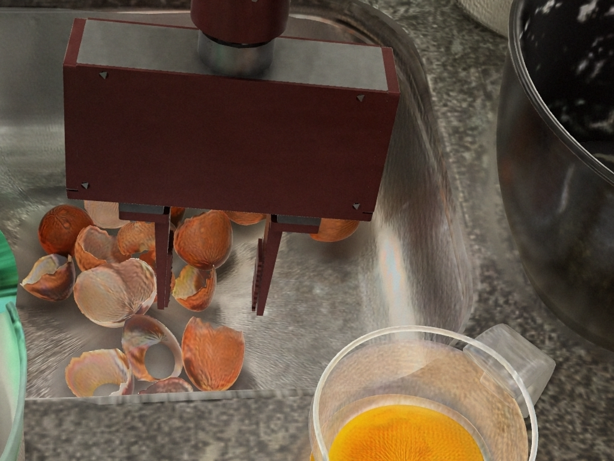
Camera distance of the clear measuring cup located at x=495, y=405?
About 0.483 m.
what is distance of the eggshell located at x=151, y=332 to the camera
About 0.740 m.
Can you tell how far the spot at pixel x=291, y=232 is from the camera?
About 0.574 m.
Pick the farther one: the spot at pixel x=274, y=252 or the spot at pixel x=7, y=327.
The spot at pixel x=274, y=252.
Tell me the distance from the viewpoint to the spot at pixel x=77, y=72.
About 0.497 m.
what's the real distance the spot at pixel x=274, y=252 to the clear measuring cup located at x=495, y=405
About 0.165 m.
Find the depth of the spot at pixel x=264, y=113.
About 0.516 m.
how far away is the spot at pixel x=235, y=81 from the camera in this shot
About 0.503 m.
